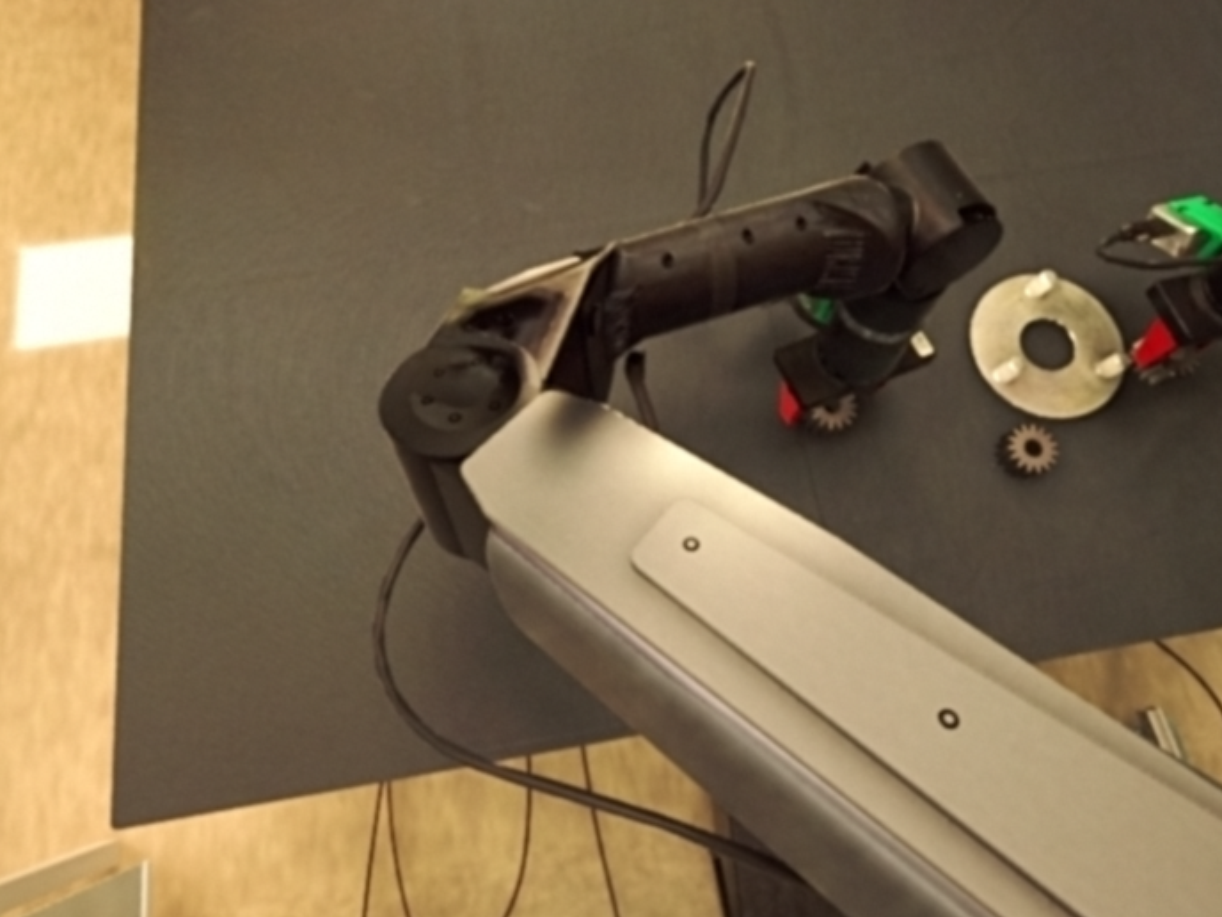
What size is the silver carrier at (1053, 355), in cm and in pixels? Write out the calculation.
Real span ≈ 13.7 cm
Edge pixels: (989, 291), (1102, 405)
Span in the image = √((1102 - 989)² + (405 - 291)²) = 161 px
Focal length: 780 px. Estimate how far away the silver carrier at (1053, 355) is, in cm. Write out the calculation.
Distance = focal length × real span / span in the image = 780 × 13.7 / 161 = 66.4 cm
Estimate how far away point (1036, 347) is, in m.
0.700
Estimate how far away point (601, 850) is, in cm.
135.7
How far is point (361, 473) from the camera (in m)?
0.645
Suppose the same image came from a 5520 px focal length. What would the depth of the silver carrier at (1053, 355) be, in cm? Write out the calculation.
Distance = focal length × real span / span in the image = 5520 × 13.7 / 161 = 469.7 cm
